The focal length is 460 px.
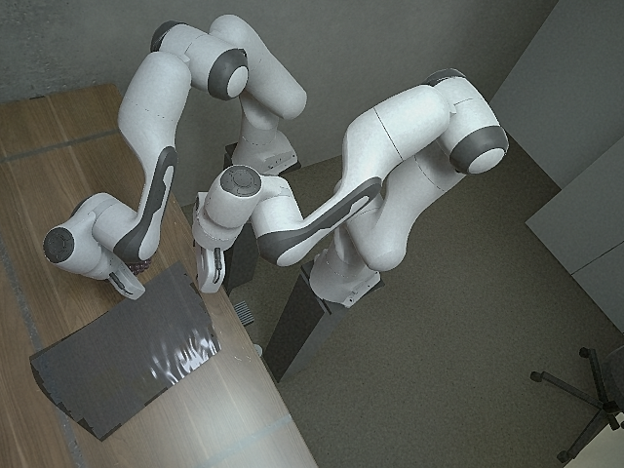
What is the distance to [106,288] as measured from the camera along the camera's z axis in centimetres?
121.8

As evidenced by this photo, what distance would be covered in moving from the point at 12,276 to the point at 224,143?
3.915ft

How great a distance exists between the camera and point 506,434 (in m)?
2.16

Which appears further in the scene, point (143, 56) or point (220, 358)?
point (143, 56)

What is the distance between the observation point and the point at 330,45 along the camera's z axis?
2017mm

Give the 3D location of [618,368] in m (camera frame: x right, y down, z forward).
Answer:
(1.274, 0.557, 1.915)

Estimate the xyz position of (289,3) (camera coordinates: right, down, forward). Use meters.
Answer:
(-0.087, -0.870, 1.722)

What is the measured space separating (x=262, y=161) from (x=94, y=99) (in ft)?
2.07

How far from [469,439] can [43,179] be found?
6.653 ft

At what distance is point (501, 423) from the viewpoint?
2182mm

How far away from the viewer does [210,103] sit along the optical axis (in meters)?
1.92

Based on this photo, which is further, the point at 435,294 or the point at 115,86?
the point at 435,294

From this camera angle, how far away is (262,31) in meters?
1.76

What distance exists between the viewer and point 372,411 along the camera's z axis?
2.08 metres

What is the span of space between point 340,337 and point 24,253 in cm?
143.2

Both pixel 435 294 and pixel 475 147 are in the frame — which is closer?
pixel 475 147

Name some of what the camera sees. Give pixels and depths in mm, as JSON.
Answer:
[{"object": "plastic wrap", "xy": [105, 370], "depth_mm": 1111}]

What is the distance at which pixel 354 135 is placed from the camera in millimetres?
798
